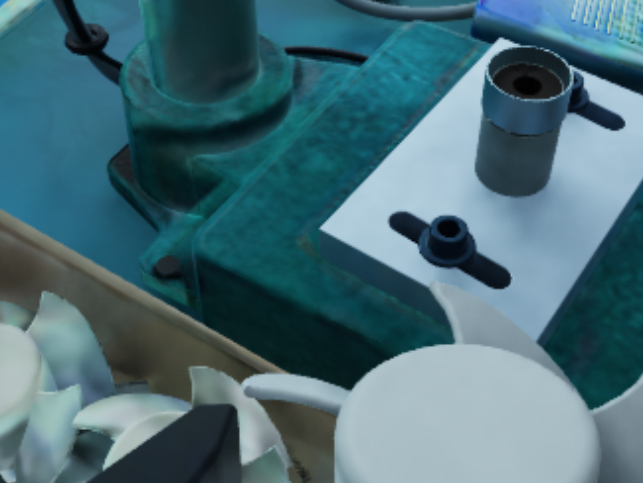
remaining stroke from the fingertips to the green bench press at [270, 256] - 16 centimetres.
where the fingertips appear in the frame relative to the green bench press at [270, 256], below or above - Below.
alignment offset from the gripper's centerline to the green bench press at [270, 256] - Left: 3 centimetres, down: 4 centimetres.
